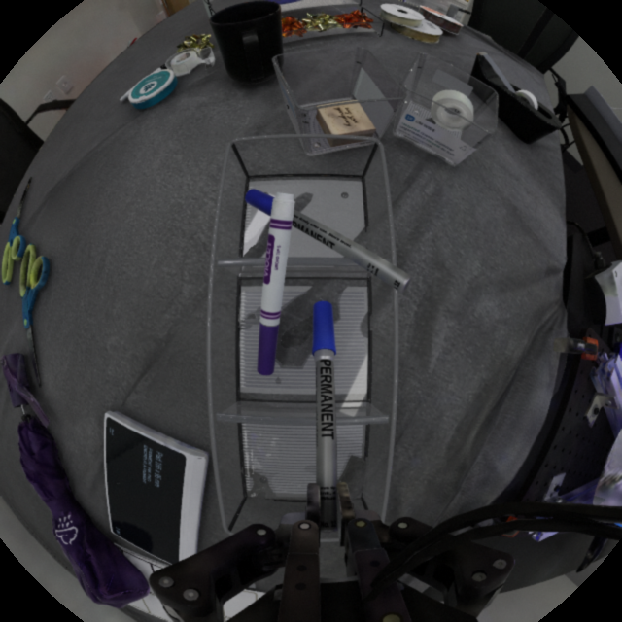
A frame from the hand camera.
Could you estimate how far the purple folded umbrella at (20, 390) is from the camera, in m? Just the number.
0.187
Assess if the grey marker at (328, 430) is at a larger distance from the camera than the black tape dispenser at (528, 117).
no
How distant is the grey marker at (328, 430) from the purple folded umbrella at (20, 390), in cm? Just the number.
40.0
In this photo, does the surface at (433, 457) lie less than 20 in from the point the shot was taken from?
yes
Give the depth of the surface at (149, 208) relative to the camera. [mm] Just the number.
238
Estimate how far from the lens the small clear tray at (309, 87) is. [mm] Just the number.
220
